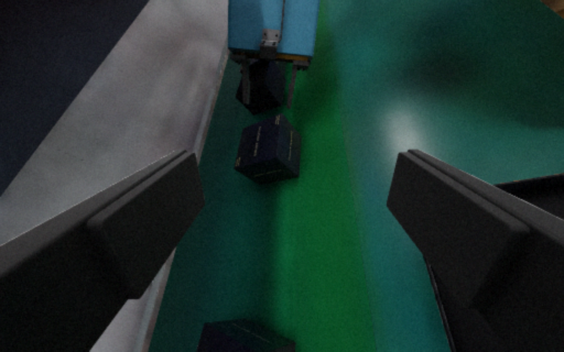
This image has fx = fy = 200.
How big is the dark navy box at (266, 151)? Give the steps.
Real span ≈ 12.2 cm
Endpoints: (265, 183), (269, 117)
Span in the image = √((269 - 265)² + (183 - 117)²) = 66 px
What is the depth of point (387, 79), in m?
0.353
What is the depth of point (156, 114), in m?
0.545
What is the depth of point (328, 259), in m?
0.278
